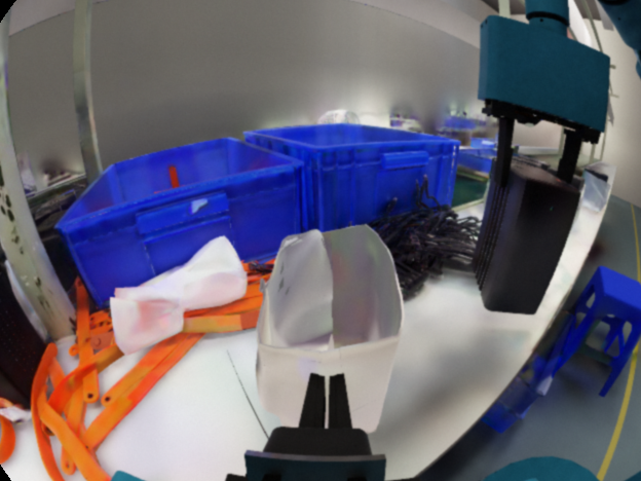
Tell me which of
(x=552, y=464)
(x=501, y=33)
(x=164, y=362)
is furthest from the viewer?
(x=552, y=464)

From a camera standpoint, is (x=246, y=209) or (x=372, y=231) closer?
(x=372, y=231)

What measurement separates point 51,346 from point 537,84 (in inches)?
25.35

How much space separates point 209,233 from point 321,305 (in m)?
0.212

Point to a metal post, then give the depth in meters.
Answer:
(42, 289), 0.230 meters

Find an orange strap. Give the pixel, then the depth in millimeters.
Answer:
(72,379), 203 millimeters

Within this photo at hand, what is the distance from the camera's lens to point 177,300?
1.037 ft

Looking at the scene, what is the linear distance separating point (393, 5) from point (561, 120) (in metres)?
1.123

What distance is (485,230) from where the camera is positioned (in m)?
0.286

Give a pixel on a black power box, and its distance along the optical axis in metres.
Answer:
(531,227), 0.198 metres

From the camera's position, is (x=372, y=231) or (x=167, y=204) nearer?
(x=372, y=231)

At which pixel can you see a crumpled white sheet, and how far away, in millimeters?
(152, 318), 282 millimeters

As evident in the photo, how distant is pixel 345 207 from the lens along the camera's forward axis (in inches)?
18.57

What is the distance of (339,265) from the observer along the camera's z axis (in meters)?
0.245

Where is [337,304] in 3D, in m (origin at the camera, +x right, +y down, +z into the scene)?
(0.016, 0.062, 0.260)

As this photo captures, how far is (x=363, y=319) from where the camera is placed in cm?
25.9

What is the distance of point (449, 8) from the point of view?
3.200ft

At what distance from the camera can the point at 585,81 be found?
0.140 metres

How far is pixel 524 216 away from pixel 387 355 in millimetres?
181

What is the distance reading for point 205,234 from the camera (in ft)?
1.227

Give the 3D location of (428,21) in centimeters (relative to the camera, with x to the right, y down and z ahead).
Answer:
(50.3, -106.0, 96.1)
